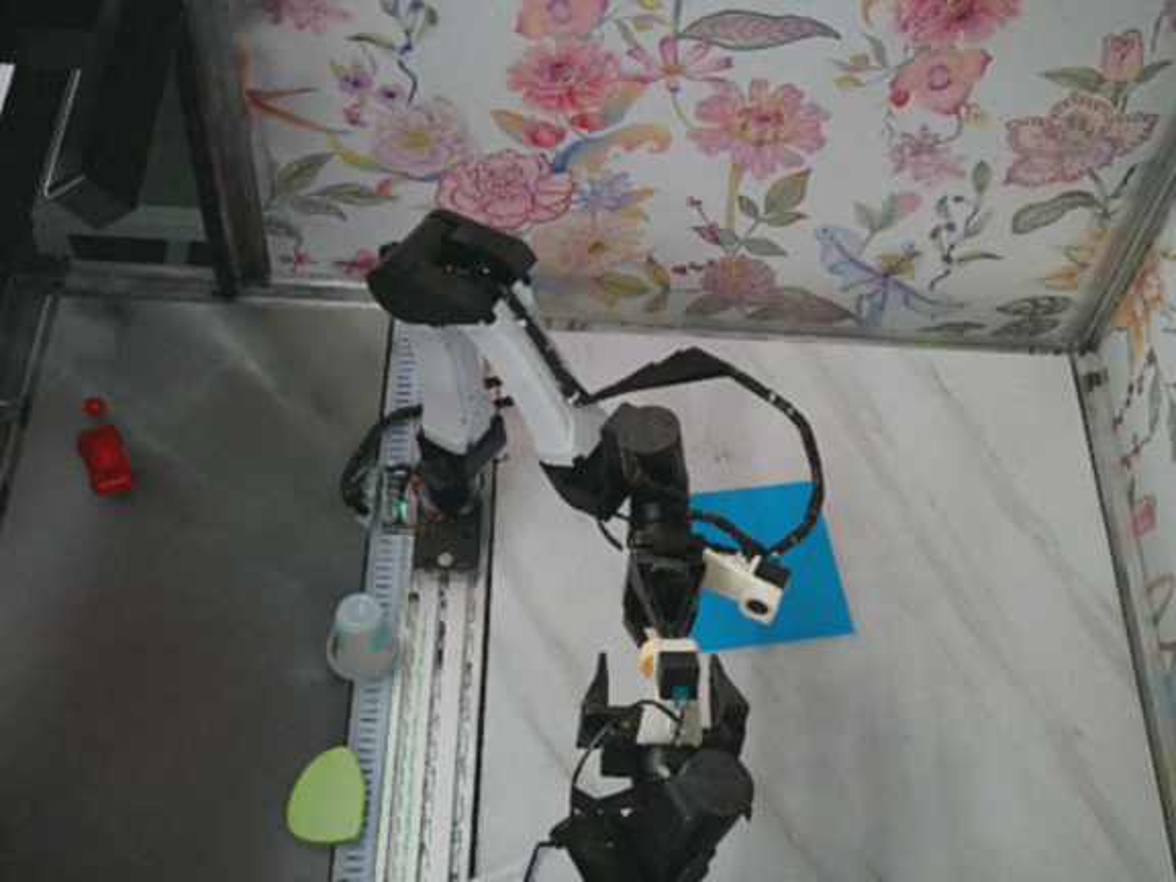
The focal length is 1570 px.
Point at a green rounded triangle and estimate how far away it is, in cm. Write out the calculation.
Location: (325, 807)
Endpoints: (326, 751), (326, 844)
Span in the image = 844 - 751 = 93 px
Physical span: about 9.3 cm
Depth = focal length * physical span / span in the image = 1570 * 9.3 / 93 = 157.0 cm
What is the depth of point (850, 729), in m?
1.634
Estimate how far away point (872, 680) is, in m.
1.668
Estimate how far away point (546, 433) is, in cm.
145.2
